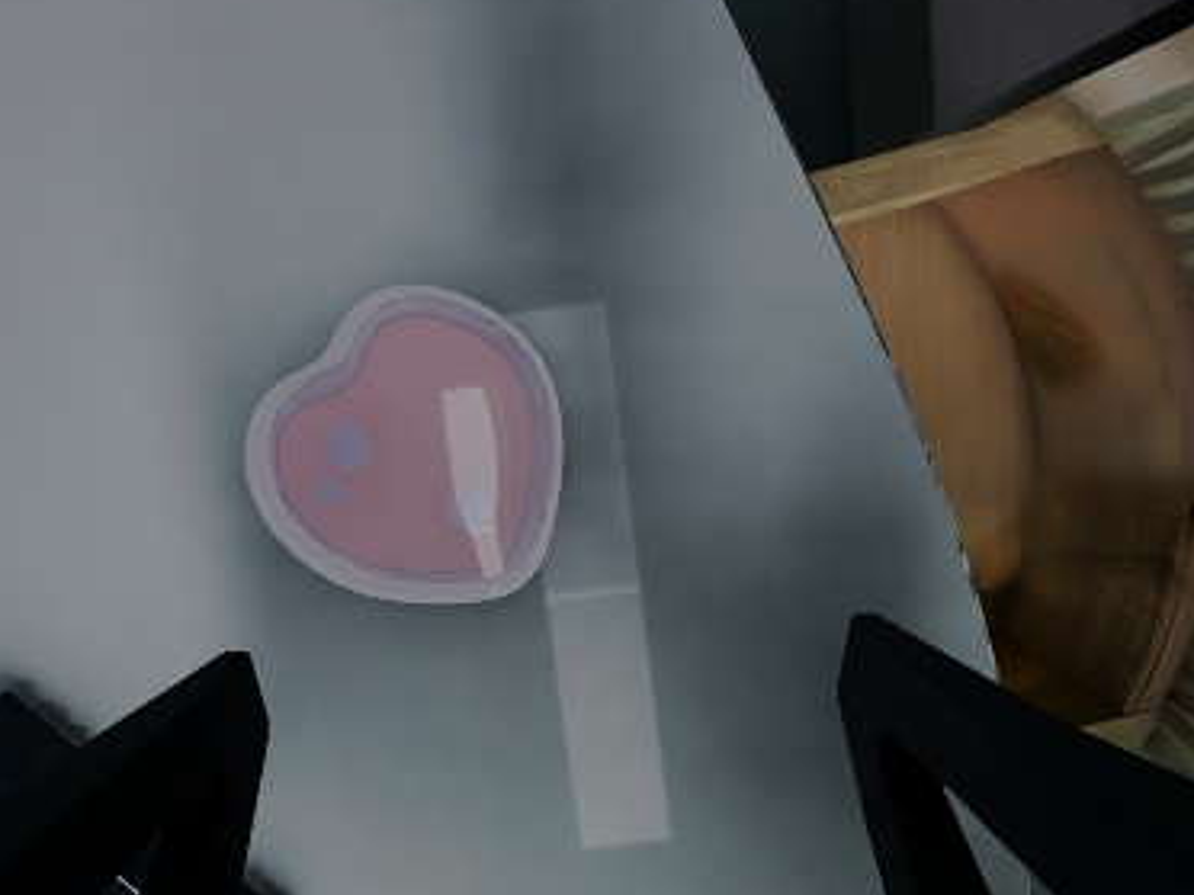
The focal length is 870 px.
Would the pink heart-shaped container at x=373, y=473 go between two walls 10 cm apart? True or false?
Answer:
true
